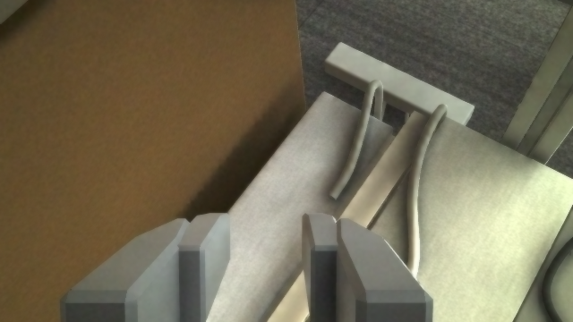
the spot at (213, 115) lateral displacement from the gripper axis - 5.3 cm left
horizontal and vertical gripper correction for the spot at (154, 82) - 7.9 cm left, then 5.8 cm up
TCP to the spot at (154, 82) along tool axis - 18.9 cm
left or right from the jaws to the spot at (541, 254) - right
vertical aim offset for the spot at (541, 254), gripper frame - 6.5 cm down
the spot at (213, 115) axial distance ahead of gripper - 27.4 cm
